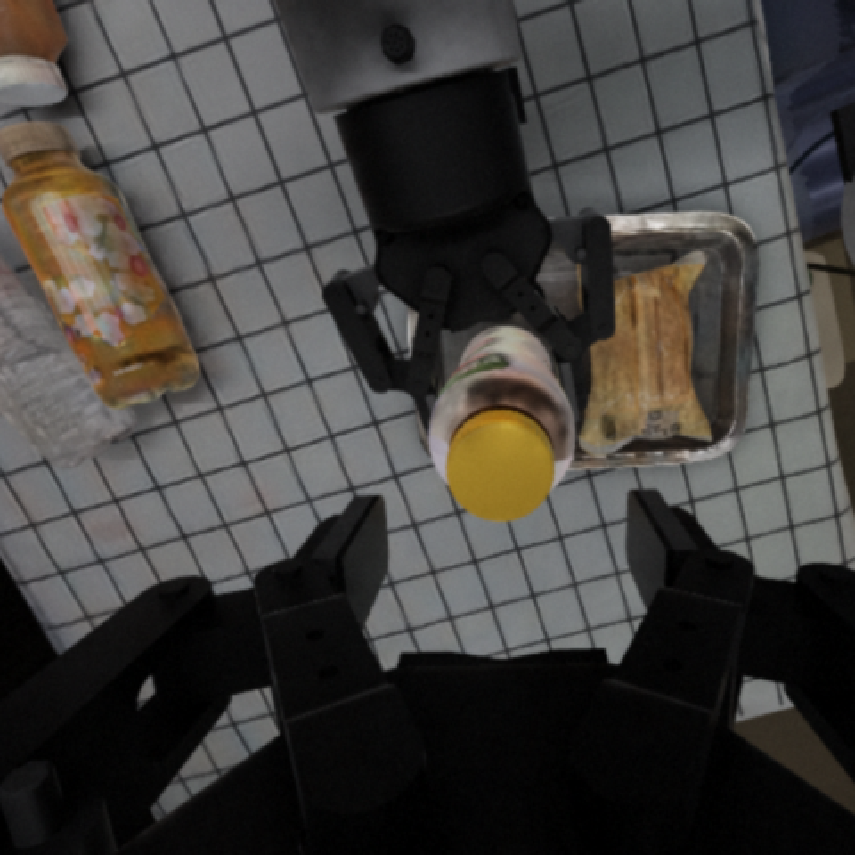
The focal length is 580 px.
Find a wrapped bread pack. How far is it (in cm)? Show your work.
Pixel: (656, 333)
Edge pixels: (642, 272), (645, 437)
Apparent span = sqrt((645 - 642)^2 + (437 - 272)^2) = 165 px
True span: about 12.4 cm
Depth = focal length * true span / apparent span = 580 * 12.4 / 165 = 43.6 cm
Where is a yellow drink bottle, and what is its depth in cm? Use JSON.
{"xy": [57, 195], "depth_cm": 35.7}
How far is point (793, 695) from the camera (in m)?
0.105
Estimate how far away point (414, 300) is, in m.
0.271
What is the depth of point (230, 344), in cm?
44.7
